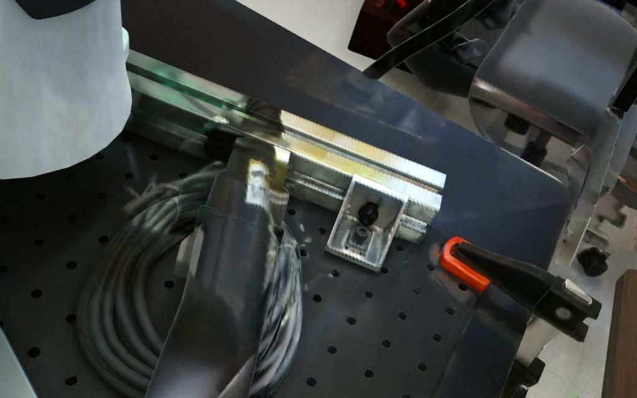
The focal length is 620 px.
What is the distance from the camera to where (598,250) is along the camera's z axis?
1624 mm

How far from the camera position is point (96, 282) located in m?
0.344

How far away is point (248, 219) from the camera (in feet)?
1.139

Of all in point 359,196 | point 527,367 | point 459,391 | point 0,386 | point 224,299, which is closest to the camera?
point 0,386

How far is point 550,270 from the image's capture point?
161.2 centimetres

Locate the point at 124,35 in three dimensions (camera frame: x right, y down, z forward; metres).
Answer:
(-0.129, -0.108, 0.410)

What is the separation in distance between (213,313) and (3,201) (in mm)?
164

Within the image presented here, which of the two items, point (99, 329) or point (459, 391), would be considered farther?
point (459, 391)

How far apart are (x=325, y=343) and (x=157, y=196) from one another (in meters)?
0.150

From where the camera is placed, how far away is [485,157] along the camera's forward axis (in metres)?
0.557

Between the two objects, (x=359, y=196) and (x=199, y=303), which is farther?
(x=359, y=196)

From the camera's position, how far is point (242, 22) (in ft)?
1.967

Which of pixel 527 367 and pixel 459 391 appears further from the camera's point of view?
pixel 527 367

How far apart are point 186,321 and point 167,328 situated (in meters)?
0.051

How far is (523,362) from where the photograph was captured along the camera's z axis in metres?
0.453

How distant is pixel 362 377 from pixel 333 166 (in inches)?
5.47

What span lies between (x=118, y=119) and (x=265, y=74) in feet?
0.712

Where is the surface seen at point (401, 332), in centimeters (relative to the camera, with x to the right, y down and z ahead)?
(5.2, 8.3, 38.6)

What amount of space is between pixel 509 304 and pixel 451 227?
2.88 inches

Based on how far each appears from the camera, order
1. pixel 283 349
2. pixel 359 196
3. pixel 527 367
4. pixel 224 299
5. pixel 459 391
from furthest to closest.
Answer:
pixel 527 367, pixel 359 196, pixel 459 391, pixel 283 349, pixel 224 299

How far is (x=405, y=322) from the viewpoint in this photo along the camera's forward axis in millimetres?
392

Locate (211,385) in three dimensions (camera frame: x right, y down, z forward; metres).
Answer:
(-0.049, 0.085, 0.280)

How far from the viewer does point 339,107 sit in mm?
549
